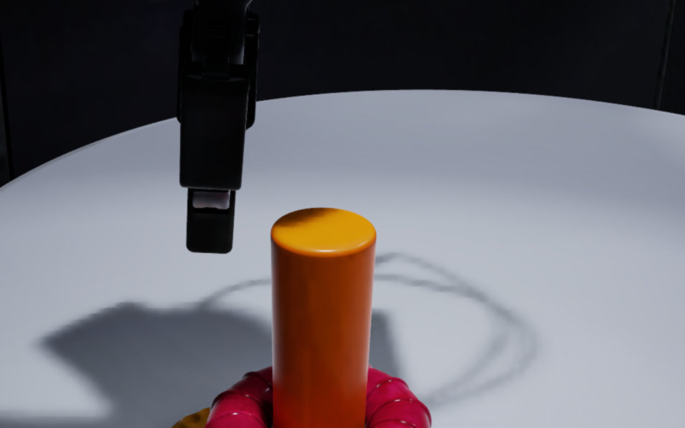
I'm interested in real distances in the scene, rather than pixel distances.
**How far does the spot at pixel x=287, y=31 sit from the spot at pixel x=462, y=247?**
around 93.0 cm

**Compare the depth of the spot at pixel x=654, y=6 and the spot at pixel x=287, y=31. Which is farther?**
the spot at pixel x=654, y=6

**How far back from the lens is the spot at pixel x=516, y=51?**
around 204.9 cm

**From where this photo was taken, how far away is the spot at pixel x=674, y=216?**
around 89.9 cm

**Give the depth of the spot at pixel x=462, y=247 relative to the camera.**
around 83.1 cm

